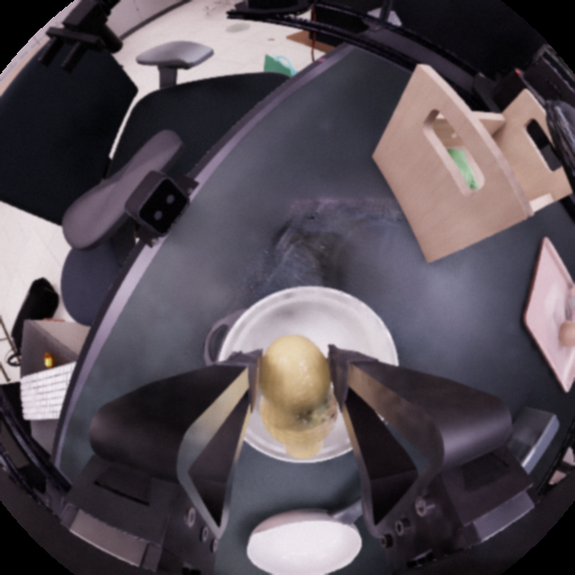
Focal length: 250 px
The straight-line distance between the white pan seen at x=301, y=551 and the pink tray seen at x=546, y=311 is 45 cm.
The pink tray seen at x=546, y=311 is at a depth of 21 cm.
From the viewpoint of this photo, the surface at x=301, y=512 is 16 cm away.
